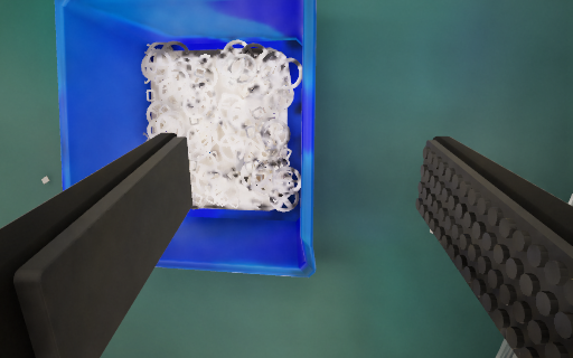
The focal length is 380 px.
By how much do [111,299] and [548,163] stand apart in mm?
213

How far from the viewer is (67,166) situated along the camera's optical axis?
17.5 cm

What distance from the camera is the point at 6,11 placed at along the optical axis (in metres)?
0.242

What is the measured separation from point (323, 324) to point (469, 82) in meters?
0.156

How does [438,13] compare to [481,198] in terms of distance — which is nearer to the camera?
[481,198]

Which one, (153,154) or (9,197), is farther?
(9,197)

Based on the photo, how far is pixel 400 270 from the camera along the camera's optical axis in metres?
0.214

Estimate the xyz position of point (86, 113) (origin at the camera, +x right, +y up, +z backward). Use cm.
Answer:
(-9.6, 3.1, -18.3)

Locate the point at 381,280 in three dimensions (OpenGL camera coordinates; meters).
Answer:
(0.053, -0.057, -0.216)

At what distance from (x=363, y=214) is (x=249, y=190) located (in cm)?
6.5

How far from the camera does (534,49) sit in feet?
0.632

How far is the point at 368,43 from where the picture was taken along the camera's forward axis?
20.6 centimetres

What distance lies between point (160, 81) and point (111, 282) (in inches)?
7.25

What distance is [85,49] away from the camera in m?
0.181

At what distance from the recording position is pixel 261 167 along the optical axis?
0.688ft

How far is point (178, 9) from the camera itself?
0.177 metres
